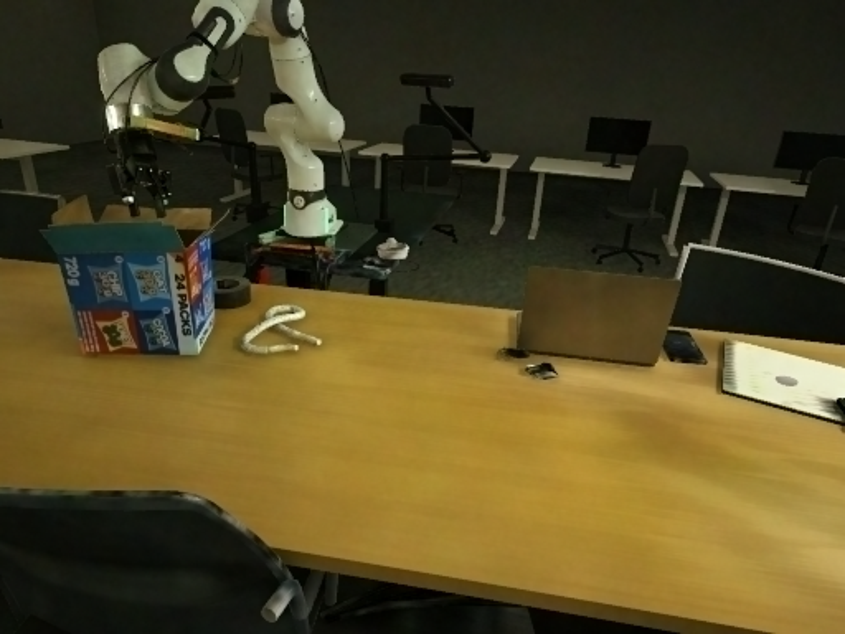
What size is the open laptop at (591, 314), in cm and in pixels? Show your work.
True span ≈ 30.6 cm
Edge pixels: (523, 307), (668, 323)
Apparent span = √((668 - 523)² + (323 - 307)²) = 146 px
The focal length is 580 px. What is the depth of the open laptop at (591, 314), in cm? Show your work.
Depth = focal length × true span / apparent span = 580 × 30.6 / 146 = 121.6 cm
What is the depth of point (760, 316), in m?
1.64
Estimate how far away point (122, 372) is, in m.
1.16
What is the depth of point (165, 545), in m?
0.68
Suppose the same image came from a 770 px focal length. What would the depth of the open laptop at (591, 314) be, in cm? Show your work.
Depth = focal length × true span / apparent span = 770 × 30.6 / 146 = 161.4 cm
